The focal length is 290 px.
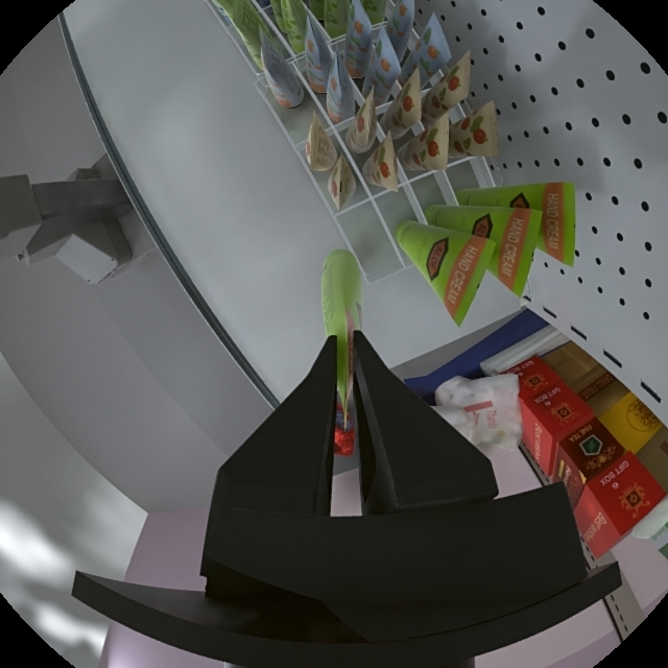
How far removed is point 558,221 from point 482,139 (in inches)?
2.76

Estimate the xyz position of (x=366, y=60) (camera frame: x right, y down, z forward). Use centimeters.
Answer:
(2.5, -20.5, 14.9)

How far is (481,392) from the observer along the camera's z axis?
132.9 centimetres

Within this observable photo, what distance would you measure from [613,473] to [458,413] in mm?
822

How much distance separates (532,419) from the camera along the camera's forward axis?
1.113m

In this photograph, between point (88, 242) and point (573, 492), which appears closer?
point (88, 242)

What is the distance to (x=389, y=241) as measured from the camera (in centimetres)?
27.0

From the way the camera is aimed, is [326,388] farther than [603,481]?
No

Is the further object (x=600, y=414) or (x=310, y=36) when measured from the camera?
(x=600, y=414)

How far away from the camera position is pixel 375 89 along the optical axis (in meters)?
0.158

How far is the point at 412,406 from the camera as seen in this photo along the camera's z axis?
0.203 feet

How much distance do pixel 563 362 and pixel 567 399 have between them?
1.054 ft

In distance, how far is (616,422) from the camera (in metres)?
0.837

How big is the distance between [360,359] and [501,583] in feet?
0.224

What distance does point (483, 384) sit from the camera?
1334 millimetres

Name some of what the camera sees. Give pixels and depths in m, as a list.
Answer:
- large bright green tube [339, 273]: 0.162 m
- gift box [606, 507]: 0.570 m

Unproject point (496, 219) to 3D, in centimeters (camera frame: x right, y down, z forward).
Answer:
(9.2, -6.5, 13.9)

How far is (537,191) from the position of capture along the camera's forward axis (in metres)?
0.125
